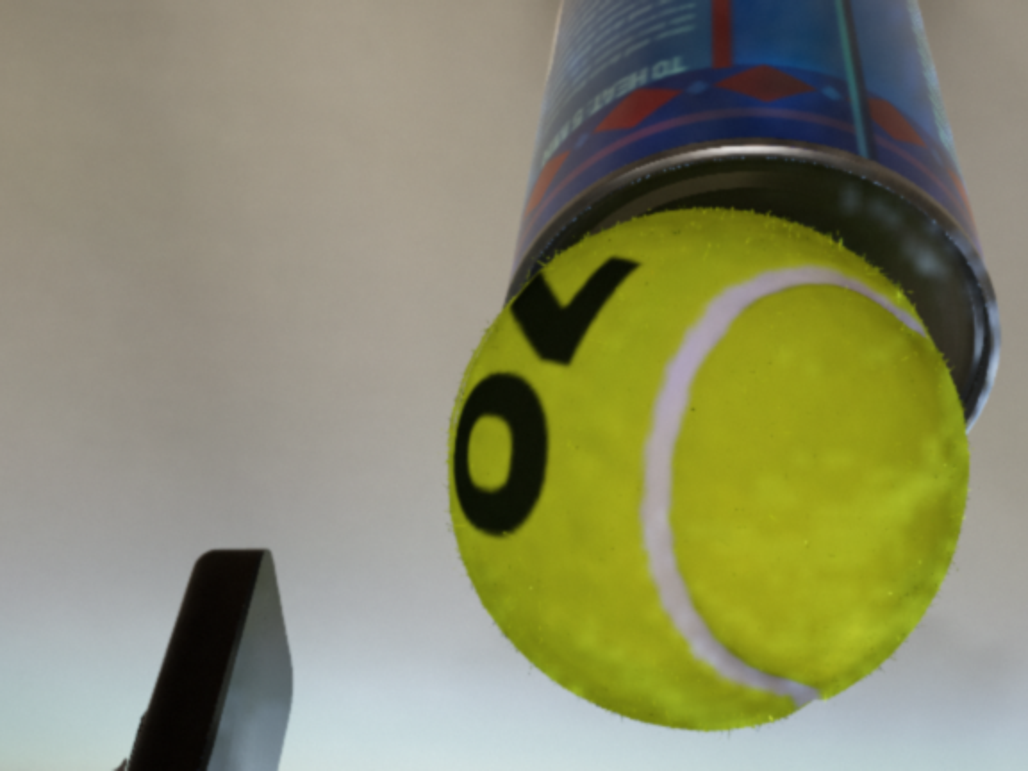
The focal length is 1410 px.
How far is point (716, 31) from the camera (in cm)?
21.3
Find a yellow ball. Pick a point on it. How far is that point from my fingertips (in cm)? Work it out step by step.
Where the fingertips would meet: at (684, 523), depth: about 16.0 cm
Yellow ball: at (643, 532), depth: about 15.3 cm
Forward = object depth - fingertip depth = 15.3 - 16.0 = -0.7 cm
Right of the fingertips: about -0.5 cm
Down from the fingertips: about 0.0 cm
Distance = sqrt(forward^2 + right^2 + down^2) = sqrt((-0.7)^2 + (-0.5)^2 + 0.0^2) = 0.9 cm
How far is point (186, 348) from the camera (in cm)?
36.2
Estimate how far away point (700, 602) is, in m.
0.15
